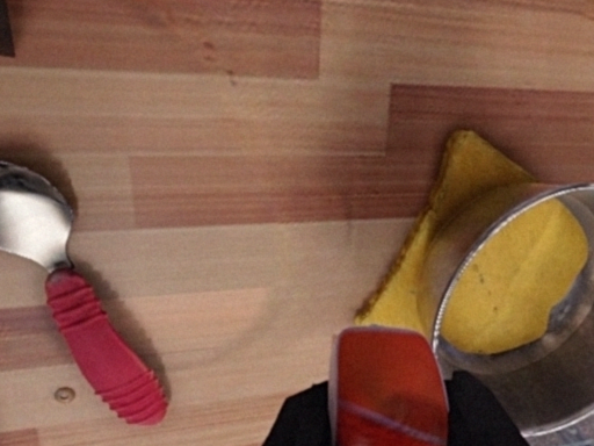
Between the silver metal bowl @ <579, 335> and the spoon @ <2, 216>, the one closer to the camera is the spoon.
Pixel <591, 124> has a depth from the camera of 8.3 inches.
From where the picture was taken, pixel <81, 381> is about 8.3 inches away.
Pixel <425, 214> and pixel <442, 304> differ in depth, and the closer of them is pixel <442, 304>.
